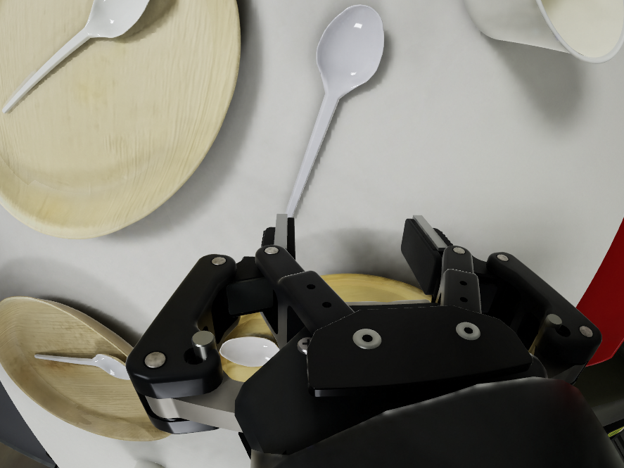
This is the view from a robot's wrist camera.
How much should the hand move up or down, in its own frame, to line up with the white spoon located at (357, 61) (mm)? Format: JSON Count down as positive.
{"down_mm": -84}
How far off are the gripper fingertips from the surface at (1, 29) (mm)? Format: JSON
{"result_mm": 297}
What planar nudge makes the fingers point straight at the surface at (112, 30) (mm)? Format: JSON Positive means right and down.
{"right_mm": -144, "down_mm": -114}
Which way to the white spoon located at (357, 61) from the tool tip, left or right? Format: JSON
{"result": "right"}
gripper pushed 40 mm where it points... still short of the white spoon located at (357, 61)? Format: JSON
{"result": true}
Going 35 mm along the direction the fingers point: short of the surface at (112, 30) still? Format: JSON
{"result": true}
